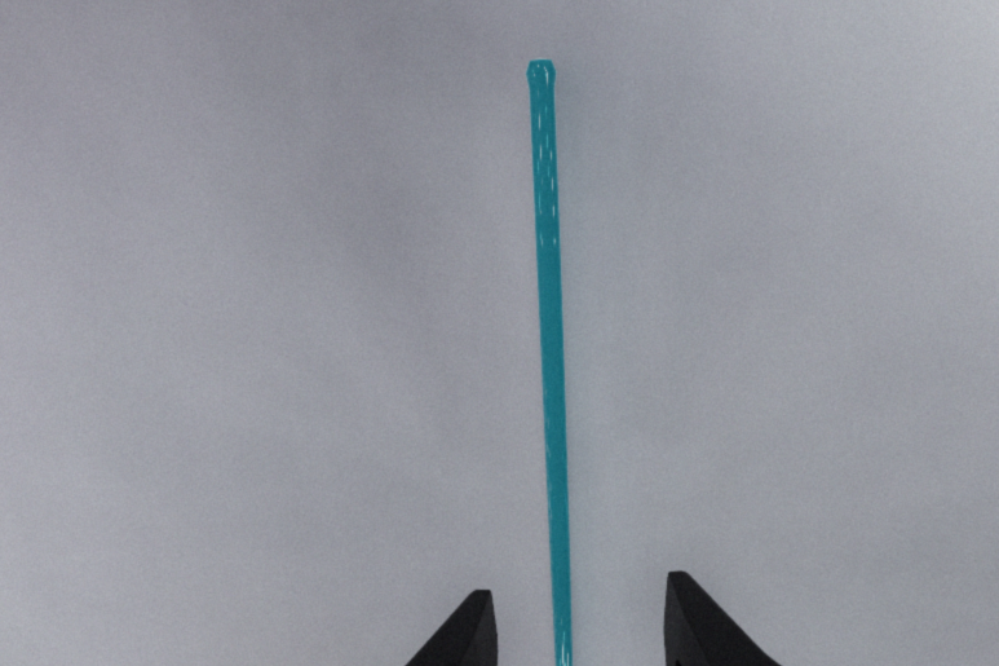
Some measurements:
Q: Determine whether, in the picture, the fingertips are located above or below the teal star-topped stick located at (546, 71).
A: below
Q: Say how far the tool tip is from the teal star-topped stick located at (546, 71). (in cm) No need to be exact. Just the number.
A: 9
